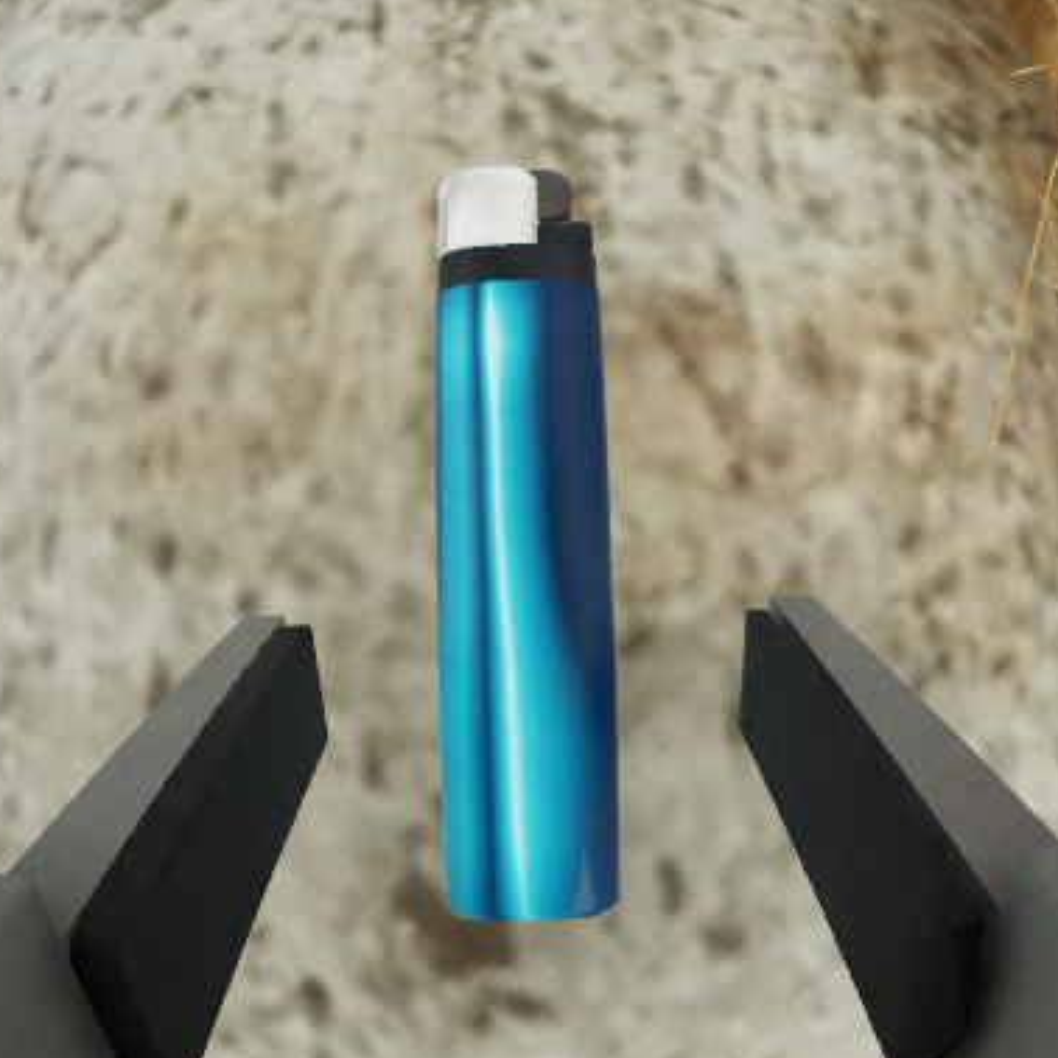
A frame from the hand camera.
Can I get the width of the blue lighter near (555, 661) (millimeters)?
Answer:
17 millimeters.
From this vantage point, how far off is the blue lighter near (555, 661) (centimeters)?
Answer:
8.0 centimeters.
